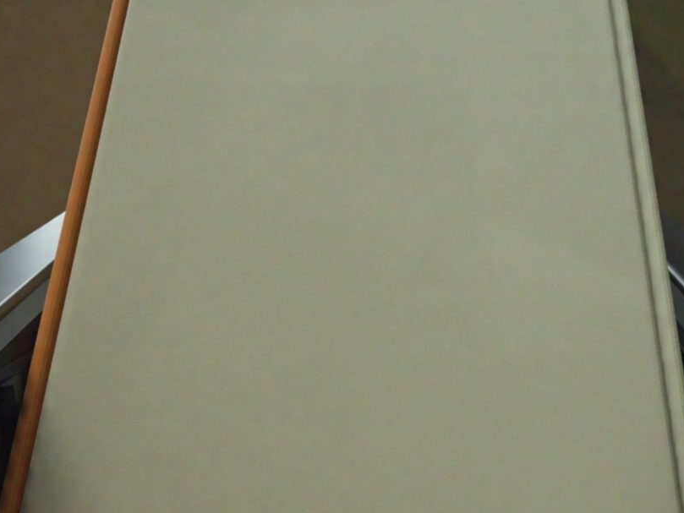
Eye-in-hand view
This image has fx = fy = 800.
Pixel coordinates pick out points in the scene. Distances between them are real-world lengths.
how far the spot at pixel 32,6 from the spot at pixel 663,111
Tell me briefly.
Answer:
About 0.15 m.
Taking 0.3 m as the threshold, is the spot at pixel 678,171 beyond it from the camera? Write 1 for yes and 0 for no.
Answer:
0
whats closer to the camera the spot at pixel 32,6 or the spot at pixel 206,199
Tell me briefly.
Answer:
The spot at pixel 206,199 is the nearer one.
What is the distance between the camera and the spot at pixel 122,37? Tell me briefly.
Answer:
0.06 m from the camera.
